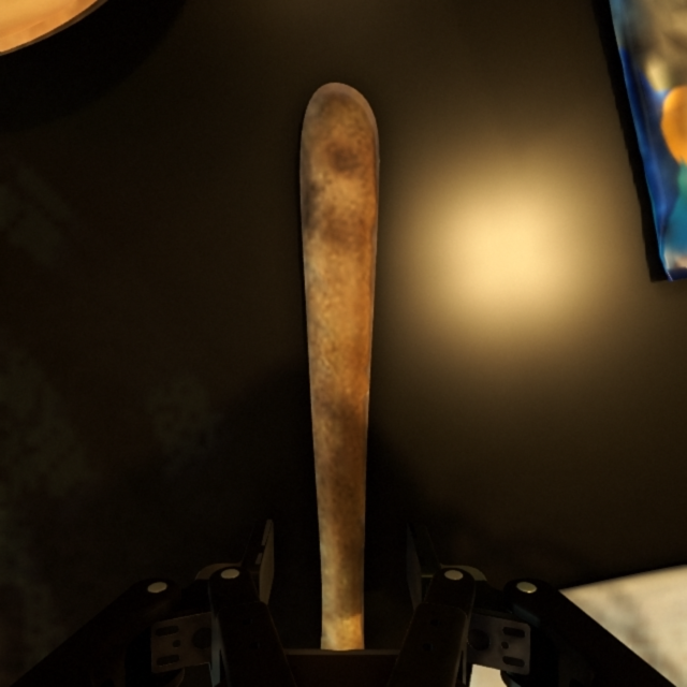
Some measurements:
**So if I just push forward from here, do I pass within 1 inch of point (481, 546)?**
no

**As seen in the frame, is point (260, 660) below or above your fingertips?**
Point (260, 660) appears below the fingertips in the frame.

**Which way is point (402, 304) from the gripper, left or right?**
I'd say right.

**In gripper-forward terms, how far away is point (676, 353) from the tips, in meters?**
0.006 meters in the pointing direction.

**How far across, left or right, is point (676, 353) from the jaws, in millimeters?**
Looks like 121 millimeters to the right.

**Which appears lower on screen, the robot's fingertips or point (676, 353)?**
The robot's fingertips are lower in the frame.

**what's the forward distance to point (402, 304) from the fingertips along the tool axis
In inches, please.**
Something like 0.3 inches.

